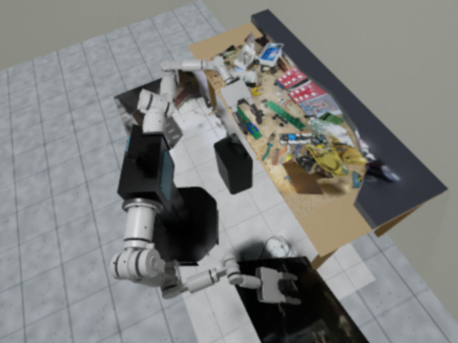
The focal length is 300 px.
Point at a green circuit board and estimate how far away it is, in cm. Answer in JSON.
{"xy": [269, 105], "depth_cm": 184.1}
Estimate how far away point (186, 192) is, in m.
2.129
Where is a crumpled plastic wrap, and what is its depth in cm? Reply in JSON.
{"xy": [334, 131], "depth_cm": 163.4}
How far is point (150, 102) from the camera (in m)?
1.551
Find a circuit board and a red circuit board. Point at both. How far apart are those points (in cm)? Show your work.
Circuit board: at (321, 102), depth ≈ 179.0 cm
Red circuit board: at (299, 97), depth ≈ 181.7 cm
Gap in the image plane ≈ 12.9 cm
Depth gap = 181.7 - 179.0 = 2.7 cm
Distance = √(gap in the image plane² + depth gap²) = √(12.9² + 2.7²) = 13.2 cm
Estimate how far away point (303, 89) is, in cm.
184.9
